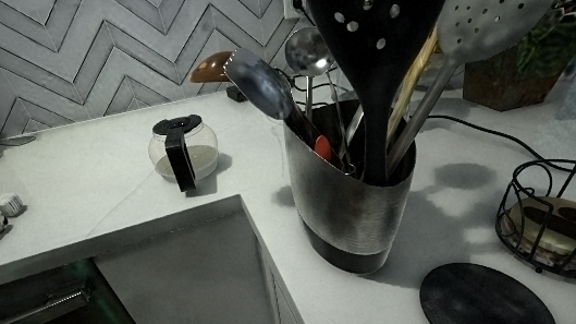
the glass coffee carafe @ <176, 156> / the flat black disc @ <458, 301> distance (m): 0.414
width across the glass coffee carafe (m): 0.130
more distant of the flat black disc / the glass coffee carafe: glass coffee carafe
